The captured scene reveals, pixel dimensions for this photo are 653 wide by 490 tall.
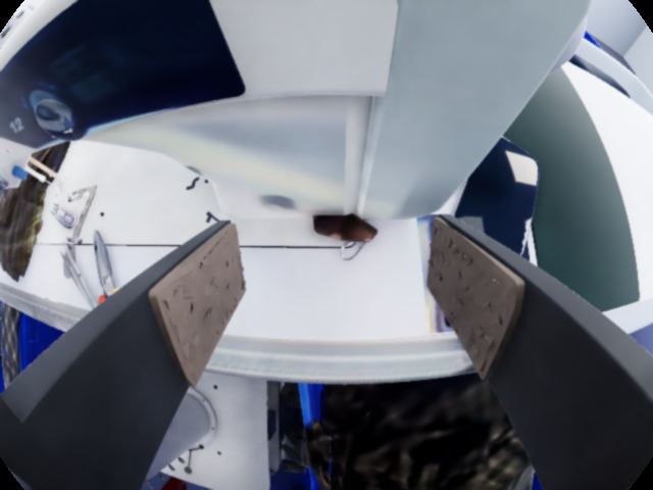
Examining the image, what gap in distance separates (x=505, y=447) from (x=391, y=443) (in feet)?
0.800

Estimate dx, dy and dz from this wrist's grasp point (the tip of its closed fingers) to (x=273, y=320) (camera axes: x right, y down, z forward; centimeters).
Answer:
(-4.7, 5.9, 12.9)

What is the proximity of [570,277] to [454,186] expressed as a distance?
0.200 m

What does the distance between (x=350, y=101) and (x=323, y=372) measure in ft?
0.629

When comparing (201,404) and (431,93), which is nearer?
(431,93)

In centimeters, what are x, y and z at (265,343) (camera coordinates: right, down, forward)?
(-5.0, 8.2, 20.9)

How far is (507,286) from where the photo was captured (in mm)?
41

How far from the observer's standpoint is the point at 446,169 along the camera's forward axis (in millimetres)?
144

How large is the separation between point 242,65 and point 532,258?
28.6 centimetres

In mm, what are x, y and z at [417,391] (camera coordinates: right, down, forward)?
(170, 272, 428)

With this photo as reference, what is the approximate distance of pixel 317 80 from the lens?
0.085m

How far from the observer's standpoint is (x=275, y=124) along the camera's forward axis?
11.5cm

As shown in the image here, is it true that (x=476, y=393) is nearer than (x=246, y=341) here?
No

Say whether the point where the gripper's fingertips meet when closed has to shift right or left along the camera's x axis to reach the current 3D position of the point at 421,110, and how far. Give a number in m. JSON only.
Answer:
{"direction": "right", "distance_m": 0.038}

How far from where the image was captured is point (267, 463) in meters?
0.562

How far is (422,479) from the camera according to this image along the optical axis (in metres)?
0.334

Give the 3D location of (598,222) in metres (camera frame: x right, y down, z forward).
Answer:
(0.353, -0.030, 0.219)

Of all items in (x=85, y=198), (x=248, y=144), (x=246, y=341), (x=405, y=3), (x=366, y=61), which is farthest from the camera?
(x=85, y=198)

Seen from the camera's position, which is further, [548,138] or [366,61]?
[548,138]

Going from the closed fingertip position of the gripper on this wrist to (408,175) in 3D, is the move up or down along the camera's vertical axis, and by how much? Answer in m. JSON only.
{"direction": "up", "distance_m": 0.046}

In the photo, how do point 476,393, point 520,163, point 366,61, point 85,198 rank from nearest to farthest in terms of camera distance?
point 366,61 → point 520,163 → point 85,198 → point 476,393

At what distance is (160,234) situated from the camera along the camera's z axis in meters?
0.240

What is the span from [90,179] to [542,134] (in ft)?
2.054

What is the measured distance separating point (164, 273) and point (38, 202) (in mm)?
516

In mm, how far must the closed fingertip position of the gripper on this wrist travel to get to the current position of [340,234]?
139

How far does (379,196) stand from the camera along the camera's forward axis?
0.185 metres

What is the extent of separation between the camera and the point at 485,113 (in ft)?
0.310
